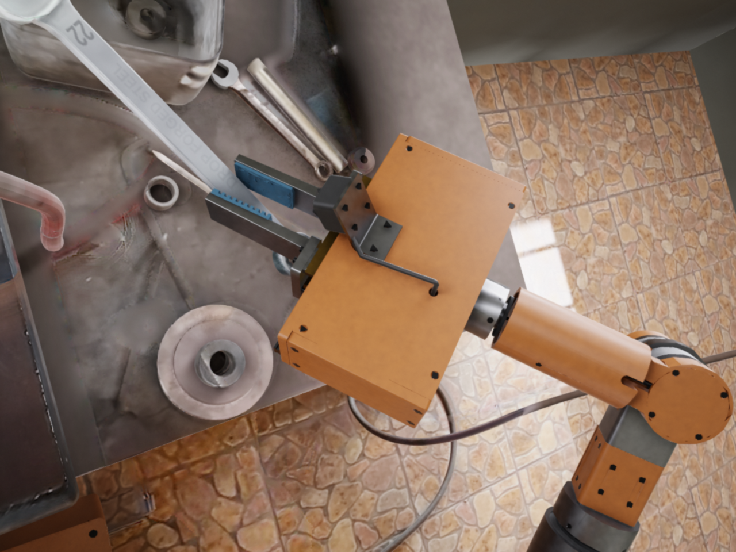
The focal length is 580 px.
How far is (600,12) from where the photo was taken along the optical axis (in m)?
1.63

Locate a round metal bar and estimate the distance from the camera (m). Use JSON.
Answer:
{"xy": [273, 90], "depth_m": 0.631}

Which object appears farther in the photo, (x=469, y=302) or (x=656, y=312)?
(x=656, y=312)

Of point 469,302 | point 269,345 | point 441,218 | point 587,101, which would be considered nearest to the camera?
point 469,302

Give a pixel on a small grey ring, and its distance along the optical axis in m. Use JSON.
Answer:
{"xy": [155, 206], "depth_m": 0.561}

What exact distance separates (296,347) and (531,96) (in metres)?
1.79

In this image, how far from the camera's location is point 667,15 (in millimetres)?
1814

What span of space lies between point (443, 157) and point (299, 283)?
0.397 feet

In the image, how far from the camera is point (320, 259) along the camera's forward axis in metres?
0.33

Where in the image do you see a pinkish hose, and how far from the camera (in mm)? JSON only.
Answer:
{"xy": [55, 230], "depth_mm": 471}

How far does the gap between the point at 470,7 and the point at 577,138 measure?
776mm

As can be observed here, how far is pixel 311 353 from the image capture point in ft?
0.99

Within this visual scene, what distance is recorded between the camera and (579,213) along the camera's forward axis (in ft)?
6.27

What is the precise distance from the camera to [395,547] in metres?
1.42

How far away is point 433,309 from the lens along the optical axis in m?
0.32

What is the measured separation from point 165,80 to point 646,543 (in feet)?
6.50

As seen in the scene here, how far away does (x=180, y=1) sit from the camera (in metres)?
0.60

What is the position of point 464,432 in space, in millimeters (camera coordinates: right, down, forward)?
(191, 310, 1155)

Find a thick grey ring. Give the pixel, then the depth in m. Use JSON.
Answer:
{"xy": [206, 356], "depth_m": 0.521}

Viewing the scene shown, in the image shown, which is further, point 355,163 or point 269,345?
point 355,163

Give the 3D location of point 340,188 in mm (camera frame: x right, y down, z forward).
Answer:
(-15, -47, 313)
